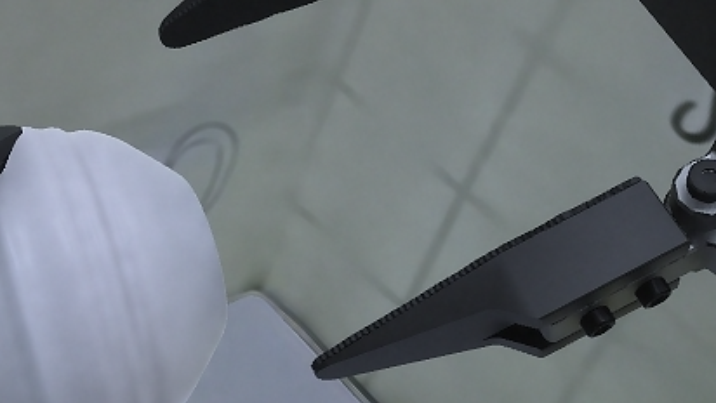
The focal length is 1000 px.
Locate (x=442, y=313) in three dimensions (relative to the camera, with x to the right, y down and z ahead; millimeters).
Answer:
(13, 17, 155)

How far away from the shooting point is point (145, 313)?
0.521 feet

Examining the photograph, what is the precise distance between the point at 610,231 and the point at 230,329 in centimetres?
43.3

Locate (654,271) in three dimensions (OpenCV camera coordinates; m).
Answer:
(0.046, 0.011, 0.155)

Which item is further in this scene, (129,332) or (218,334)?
(218,334)

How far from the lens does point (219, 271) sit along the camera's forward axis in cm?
17.6

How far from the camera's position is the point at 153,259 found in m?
0.16

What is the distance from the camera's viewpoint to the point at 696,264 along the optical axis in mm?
162

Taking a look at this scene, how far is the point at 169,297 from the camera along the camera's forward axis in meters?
0.16

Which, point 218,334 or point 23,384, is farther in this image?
point 218,334

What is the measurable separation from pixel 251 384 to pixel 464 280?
1.328ft

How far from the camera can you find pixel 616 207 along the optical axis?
0.15 m

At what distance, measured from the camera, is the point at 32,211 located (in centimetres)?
15.4

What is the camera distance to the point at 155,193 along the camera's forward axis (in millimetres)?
168

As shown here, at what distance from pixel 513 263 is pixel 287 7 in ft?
0.26

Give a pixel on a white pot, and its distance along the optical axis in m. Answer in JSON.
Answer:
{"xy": [113, 320], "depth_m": 0.155}
